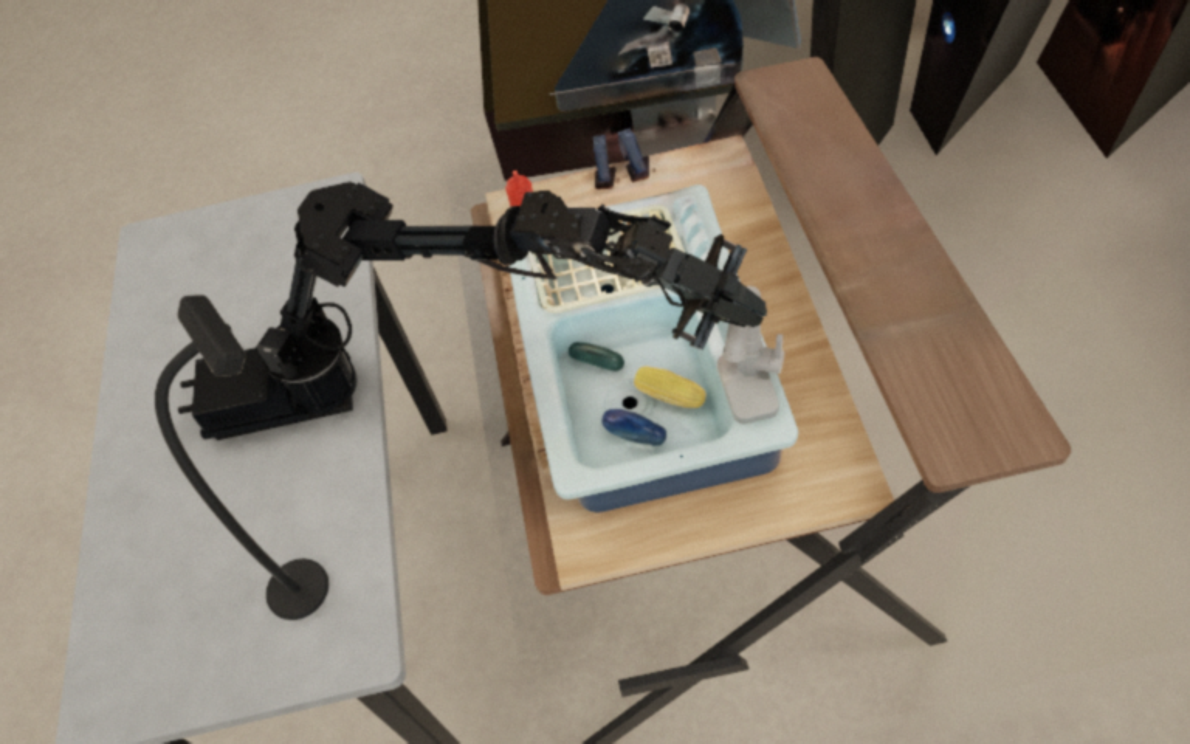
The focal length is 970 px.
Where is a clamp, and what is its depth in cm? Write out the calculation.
Position in the image: (637, 172)
Edges: (626, 128), (642, 179)
Size in the image = √((642 − 626)² + (179 − 128)²) = 53 px
True size ≈ 7.7 cm
Depth = focal length × true size ÷ size in the image = 970 × 7.7 ÷ 53 = 140.9 cm
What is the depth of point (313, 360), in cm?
117.4
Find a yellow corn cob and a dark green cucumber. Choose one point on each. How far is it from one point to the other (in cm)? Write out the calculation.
Yellow corn cob: pixel (674, 385), depth ≈ 110.3 cm
Dark green cucumber: pixel (588, 357), depth ≈ 115.5 cm
Offset in the image plane ≈ 10.4 cm
Depth offset = 115.5 − 110.3 = 5.2 cm
Total distance = √(offset in the image plane² + depth offset²) = √(10.4² + 5.2²) = 11.6 cm
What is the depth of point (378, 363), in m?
1.288
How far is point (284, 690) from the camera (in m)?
1.043
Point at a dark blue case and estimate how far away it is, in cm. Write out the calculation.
Position in the image: (704, 34)
Edges: (572, 58), (742, 30)
Size in the image = √((742 − 572)² + (58 − 30)²) = 172 px
True size ≈ 28.7 cm
Depth = focal length × true size ÷ size in the image = 970 × 28.7 ÷ 172 = 161.9 cm
